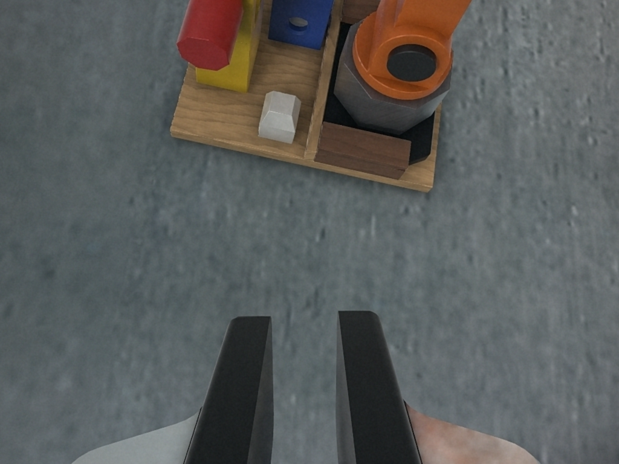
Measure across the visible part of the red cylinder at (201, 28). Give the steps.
Physical span: about 1.6 cm
Edge pixels: (182, 24), (236, 38)
Span in pixels = sqrt((236 - 182)^2 + (38 - 24)^2) = 56 px
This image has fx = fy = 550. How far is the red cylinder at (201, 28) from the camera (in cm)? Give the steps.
Distance = focal length * physical span / span in pixels = 550 * 1.6 / 56 = 15.7 cm
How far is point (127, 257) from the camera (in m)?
0.198
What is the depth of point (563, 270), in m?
0.222
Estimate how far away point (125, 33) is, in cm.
22.4
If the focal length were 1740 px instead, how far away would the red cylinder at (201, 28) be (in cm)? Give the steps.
Distance = focal length * physical span / span in pixels = 1740 * 1.6 / 56 = 49.7 cm
